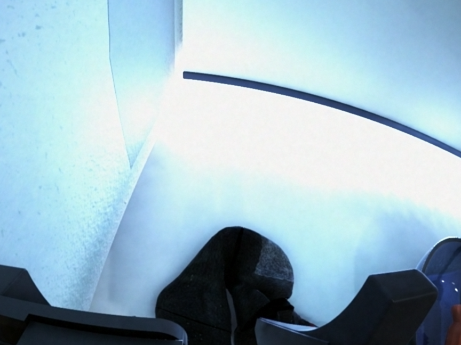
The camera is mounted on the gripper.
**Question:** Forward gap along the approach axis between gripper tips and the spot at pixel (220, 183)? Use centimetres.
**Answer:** 16.0 centimetres ahead.

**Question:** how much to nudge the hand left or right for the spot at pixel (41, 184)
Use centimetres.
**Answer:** Probably 8.3 centimetres to the left.

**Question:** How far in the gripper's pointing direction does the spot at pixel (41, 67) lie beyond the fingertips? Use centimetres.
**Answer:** Around 0.8 centimetres to go.

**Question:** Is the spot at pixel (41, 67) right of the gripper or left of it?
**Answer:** Should be left.

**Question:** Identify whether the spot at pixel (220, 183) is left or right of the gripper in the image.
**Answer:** Hmm, right.

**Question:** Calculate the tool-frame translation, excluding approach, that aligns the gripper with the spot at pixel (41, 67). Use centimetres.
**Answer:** Move 7.4 centimetres to the left and 15.2 centimetres up.

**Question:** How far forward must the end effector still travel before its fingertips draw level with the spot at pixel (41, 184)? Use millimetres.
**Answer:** The spot at pixel (41, 184): 8 millimetres.

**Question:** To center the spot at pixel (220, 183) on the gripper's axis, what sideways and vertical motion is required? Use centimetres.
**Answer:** The sideways and vertical offset from the gripper's axis to the spot at pixel (220, 183) is 2.3 centimetres to the right and 3.7 centimetres up.

